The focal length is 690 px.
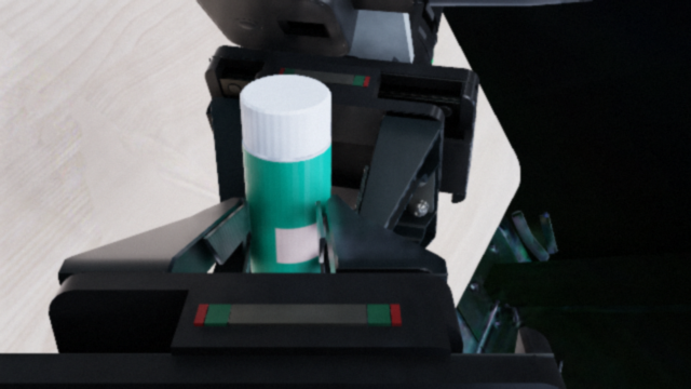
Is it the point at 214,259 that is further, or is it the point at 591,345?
the point at 591,345

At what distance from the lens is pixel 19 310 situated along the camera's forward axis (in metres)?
0.351

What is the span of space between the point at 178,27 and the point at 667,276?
1.306 m

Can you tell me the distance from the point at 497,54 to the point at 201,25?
4.043 feet

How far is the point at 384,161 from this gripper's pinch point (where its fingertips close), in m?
0.043

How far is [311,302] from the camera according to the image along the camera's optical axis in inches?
4.52

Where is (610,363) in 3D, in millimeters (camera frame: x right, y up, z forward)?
(595, -379, 1540)

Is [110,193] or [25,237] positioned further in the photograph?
[110,193]

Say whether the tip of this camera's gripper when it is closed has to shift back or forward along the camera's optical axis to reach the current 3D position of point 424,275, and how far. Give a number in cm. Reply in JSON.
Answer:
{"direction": "back", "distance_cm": 8.2}

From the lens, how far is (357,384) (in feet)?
0.330

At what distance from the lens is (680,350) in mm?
1473

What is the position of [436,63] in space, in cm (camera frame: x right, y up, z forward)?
(8.6, 12.4, 64.7)

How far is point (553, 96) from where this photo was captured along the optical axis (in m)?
1.617

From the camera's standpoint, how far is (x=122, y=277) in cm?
12.1

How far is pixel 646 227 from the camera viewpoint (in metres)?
1.653

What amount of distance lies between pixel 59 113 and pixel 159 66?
74 millimetres

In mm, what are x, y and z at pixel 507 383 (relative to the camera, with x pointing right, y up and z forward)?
(24, -28, 101)

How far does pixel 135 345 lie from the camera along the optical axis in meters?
0.124

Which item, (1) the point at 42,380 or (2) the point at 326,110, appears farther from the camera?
(2) the point at 326,110

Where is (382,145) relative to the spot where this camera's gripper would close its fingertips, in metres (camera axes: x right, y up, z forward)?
(0.029, 0.024, 0.026)

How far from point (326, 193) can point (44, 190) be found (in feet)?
0.779

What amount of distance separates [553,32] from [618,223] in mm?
522

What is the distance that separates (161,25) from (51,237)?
0.151m

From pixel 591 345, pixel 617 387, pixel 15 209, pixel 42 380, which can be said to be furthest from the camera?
pixel 591 345

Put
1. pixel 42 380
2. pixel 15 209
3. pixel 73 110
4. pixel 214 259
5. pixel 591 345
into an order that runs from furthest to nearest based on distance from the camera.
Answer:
1. pixel 591 345
2. pixel 73 110
3. pixel 15 209
4. pixel 214 259
5. pixel 42 380

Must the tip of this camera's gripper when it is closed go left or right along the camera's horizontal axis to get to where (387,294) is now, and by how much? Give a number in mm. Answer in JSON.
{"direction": "right", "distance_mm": 24}

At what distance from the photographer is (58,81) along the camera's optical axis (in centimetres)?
38.1
